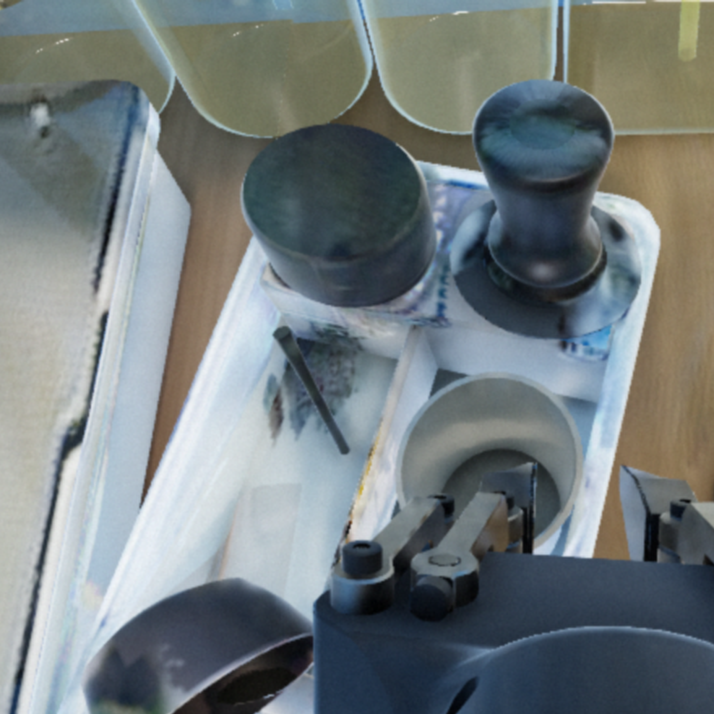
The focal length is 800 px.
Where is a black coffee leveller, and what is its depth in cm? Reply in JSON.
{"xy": [343, 192], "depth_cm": 27.0}
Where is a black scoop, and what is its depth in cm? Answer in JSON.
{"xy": [265, 656], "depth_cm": 18.6}
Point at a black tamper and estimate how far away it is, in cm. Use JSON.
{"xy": [583, 283], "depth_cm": 27.2}
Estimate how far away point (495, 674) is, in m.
0.096
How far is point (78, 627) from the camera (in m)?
0.276
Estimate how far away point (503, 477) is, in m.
0.200
